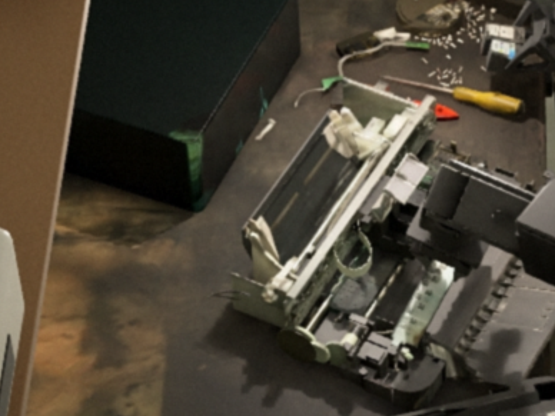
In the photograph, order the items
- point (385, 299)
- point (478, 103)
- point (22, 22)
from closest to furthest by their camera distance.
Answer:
point (22, 22) → point (385, 299) → point (478, 103)

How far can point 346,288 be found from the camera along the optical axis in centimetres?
327.0

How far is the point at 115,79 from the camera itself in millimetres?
3400

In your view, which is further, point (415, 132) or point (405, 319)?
point (415, 132)

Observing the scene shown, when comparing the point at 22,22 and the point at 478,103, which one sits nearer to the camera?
the point at 22,22

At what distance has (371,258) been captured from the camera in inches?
127.54

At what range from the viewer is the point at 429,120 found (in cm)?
343.1

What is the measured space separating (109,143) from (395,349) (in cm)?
51.6

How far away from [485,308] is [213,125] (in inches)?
17.83

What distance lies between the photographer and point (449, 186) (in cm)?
297.8

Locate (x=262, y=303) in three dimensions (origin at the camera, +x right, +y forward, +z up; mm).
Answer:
(-20, 3255, -128)

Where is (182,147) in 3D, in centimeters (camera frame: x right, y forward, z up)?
(-13.0, 332.5, 8.2)

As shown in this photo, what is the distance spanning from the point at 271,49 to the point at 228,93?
0.479 feet

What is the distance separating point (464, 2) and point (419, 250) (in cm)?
64.5

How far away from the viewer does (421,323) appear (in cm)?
315.0

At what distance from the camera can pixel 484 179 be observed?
9.714ft

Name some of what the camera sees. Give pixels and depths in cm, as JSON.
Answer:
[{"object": "round magnetic dish", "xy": [424, 5], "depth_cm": 365.4}, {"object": "yellow screwdriver", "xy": [517, 106], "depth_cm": 350.0}]

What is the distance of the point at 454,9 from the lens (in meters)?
3.64
